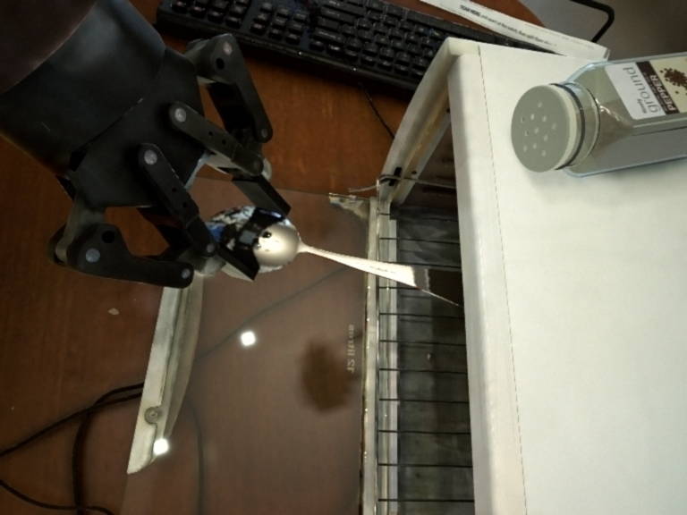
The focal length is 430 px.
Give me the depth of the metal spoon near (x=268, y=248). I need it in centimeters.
26.9 cm

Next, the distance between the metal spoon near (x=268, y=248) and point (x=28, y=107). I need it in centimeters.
14.3 cm

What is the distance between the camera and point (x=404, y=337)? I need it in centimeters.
36.3 cm

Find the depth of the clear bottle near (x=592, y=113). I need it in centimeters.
18.9 cm

